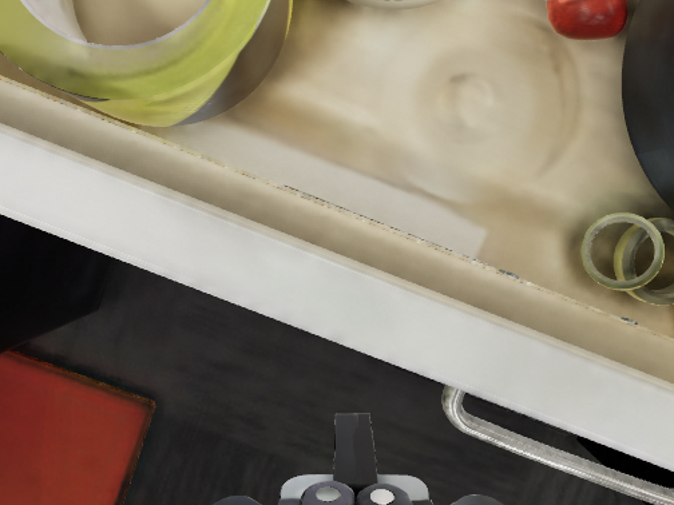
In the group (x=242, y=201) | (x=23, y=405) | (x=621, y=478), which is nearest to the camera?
(x=242, y=201)

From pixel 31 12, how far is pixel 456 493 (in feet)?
3.21

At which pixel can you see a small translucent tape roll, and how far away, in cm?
[631, 286], 24.3 cm

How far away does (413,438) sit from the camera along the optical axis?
1002mm

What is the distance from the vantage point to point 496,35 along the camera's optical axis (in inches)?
9.84

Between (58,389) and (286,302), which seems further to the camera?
(58,389)

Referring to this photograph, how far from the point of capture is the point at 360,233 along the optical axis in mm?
177

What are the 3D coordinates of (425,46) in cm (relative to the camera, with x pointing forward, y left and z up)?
(25.0, -3.6, 8.4)

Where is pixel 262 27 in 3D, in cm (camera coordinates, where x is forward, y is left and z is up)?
(20.8, 2.5, 7.6)

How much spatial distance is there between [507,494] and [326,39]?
3.082 feet

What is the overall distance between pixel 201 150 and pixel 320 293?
0.401ft

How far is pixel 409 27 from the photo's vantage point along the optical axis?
0.25 meters

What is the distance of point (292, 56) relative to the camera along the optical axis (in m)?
0.25

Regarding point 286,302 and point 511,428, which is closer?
point 286,302

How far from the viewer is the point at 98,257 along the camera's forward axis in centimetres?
83.9

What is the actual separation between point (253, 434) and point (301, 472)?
9.9 cm

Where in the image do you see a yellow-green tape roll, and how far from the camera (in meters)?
(14,6), 0.199 meters

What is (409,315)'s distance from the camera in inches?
6.14

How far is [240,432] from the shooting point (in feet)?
3.29
